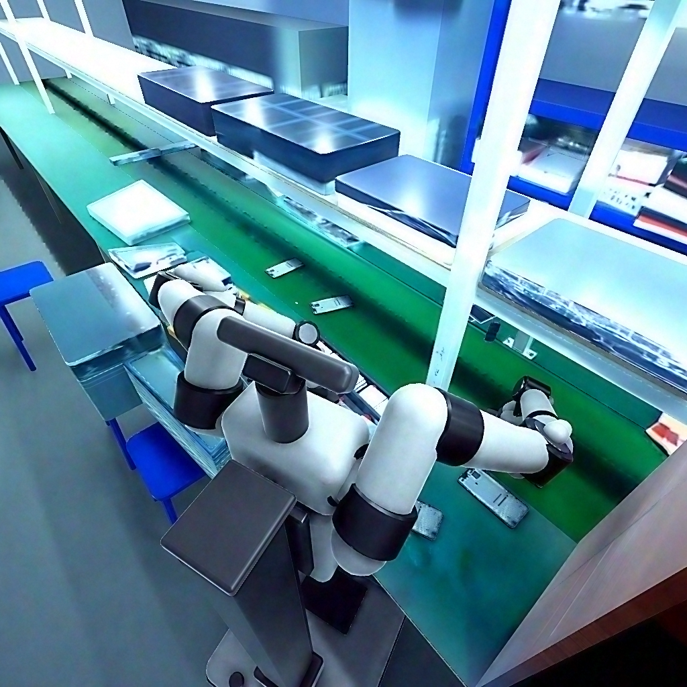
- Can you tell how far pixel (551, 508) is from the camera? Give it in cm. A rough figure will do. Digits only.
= 99
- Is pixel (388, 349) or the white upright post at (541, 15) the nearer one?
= white upright post at (541, 15)
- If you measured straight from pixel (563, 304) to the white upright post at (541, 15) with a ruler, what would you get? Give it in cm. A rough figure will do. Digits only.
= 41
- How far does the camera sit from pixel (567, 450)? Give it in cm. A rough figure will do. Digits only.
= 62
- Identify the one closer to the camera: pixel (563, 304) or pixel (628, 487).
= pixel (563, 304)
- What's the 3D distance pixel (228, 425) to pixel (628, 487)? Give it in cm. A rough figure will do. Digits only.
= 103
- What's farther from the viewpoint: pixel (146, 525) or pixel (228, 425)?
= pixel (146, 525)
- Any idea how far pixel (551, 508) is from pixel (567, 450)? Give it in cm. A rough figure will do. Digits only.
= 47
